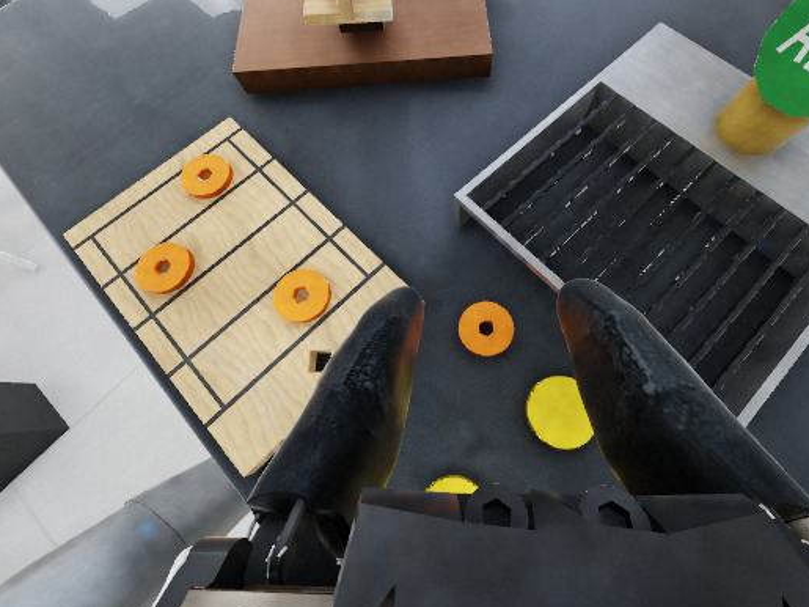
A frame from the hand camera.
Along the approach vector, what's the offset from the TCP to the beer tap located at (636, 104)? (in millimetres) 97mm
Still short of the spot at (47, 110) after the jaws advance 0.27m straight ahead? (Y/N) N
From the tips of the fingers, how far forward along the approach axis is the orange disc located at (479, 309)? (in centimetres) 3.4cm
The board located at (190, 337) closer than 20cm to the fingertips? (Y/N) Y
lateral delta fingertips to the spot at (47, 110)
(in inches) left: 10.5in
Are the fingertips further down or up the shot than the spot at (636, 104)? down
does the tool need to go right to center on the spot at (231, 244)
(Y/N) N
